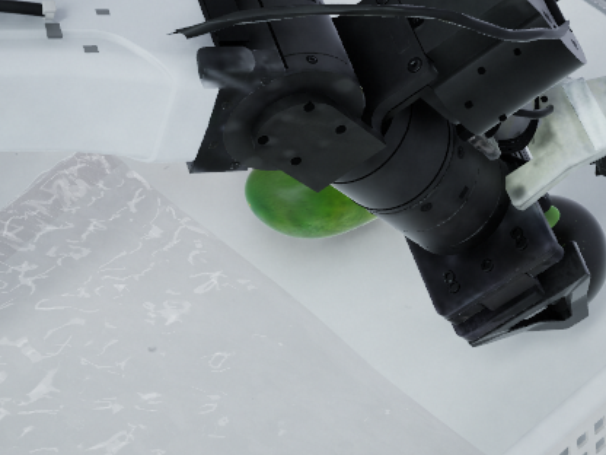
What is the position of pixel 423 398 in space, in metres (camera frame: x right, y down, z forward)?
(0.063, 0.090, 0.772)

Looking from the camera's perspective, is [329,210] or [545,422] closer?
[545,422]

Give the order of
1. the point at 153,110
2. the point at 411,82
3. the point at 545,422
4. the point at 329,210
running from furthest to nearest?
1. the point at 329,210
2. the point at 545,422
3. the point at 411,82
4. the point at 153,110

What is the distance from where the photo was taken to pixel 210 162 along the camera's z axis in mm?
564

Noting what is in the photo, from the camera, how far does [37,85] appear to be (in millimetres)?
513

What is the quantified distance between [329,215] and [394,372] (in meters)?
0.091

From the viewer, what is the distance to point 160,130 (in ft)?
1.773

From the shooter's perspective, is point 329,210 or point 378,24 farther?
point 329,210

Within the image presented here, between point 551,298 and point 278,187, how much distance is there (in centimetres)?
17.8

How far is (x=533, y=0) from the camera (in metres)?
0.581

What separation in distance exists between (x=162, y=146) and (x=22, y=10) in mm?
74

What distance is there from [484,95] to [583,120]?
0.311 feet

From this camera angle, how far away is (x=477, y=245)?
2.225 feet

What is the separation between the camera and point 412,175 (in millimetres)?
622

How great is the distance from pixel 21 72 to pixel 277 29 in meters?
0.099

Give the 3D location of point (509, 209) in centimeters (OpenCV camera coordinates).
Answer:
(9.5, -0.8, 67.6)

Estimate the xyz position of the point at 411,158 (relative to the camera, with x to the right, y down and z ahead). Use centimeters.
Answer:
(4.6, -2.9, 61.5)

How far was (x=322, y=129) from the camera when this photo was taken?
1.831 ft

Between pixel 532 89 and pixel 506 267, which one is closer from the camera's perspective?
pixel 532 89

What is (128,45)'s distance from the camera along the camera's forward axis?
52.2 cm

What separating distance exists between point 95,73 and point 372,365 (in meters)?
0.316

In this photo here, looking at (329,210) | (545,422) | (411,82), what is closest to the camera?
(411,82)

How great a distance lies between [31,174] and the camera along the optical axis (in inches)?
33.80
